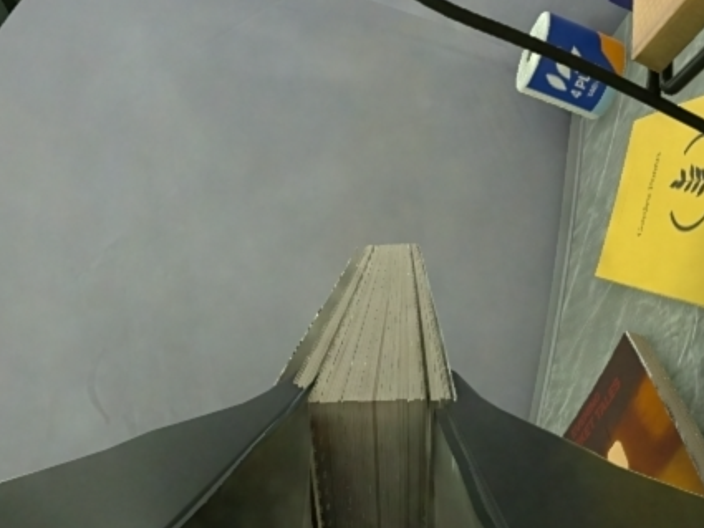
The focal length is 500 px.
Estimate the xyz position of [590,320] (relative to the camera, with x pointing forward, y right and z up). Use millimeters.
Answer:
(428, 219, -54)

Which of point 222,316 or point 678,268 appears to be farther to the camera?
point 222,316

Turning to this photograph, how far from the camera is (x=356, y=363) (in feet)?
0.30

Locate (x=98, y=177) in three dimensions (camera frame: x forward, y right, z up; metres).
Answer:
(0.546, -0.304, 0.098)

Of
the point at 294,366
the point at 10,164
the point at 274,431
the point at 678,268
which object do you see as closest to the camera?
the point at 274,431

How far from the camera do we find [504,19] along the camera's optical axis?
607 millimetres

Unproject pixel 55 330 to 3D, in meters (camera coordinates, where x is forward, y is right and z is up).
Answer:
(0.494, -0.331, -0.076)

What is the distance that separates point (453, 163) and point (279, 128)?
0.706 feet

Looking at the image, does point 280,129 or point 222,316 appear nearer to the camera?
point 222,316

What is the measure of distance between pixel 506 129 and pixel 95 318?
54.9 centimetres

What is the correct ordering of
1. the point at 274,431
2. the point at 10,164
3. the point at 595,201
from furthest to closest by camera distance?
the point at 10,164 > the point at 595,201 > the point at 274,431

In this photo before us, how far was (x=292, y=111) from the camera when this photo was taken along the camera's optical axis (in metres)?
0.59

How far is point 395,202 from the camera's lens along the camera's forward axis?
0.57 m

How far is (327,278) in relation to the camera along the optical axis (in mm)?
540

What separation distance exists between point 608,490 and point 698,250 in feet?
0.98

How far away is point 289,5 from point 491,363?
54.1cm

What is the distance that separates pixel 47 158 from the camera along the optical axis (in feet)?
1.79

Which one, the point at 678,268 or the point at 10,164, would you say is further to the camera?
the point at 10,164

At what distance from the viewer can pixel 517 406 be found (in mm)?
518

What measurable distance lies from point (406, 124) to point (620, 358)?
0.39 m

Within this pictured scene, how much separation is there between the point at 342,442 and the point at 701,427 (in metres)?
0.26

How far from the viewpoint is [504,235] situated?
0.58m

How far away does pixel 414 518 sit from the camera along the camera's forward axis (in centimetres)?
7.8
